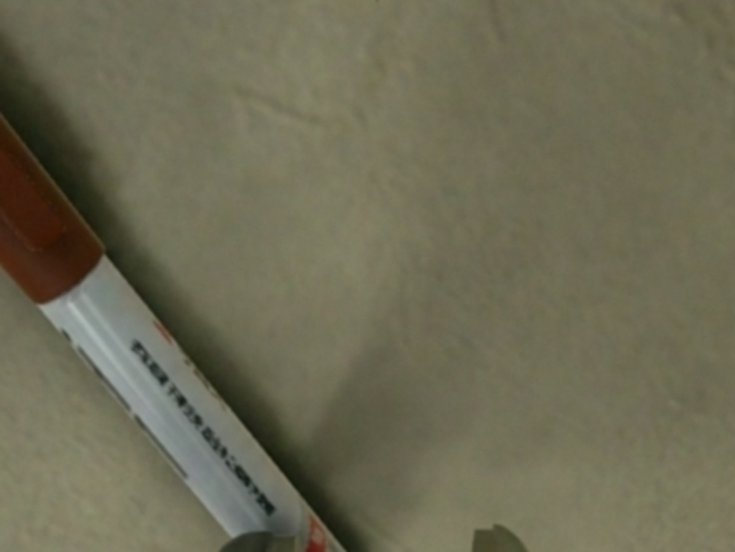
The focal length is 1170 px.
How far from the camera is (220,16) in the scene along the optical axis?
136 mm

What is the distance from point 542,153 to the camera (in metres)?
0.144

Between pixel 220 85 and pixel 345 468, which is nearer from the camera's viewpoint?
pixel 220 85

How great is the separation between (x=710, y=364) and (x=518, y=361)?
2.6cm

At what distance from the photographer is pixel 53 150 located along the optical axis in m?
0.144

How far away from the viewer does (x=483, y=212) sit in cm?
14.8

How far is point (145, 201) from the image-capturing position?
0.482 feet

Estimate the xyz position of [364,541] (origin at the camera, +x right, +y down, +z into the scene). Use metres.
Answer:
(0.000, 0.038, 0.171)

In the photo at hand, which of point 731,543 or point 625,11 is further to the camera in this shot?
point 731,543

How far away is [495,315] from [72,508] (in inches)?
2.59

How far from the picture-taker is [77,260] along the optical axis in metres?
0.139

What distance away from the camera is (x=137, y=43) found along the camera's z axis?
138mm

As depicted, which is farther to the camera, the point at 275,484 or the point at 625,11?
the point at 275,484

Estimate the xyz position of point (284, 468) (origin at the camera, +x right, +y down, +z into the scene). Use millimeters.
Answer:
(-12, 27, 165)

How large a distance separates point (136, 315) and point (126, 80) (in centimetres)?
2.8

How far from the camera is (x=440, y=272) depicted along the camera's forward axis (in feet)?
0.498

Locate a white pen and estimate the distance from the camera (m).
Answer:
(233, 485), 0.153 m

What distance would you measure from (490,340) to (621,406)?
21mm
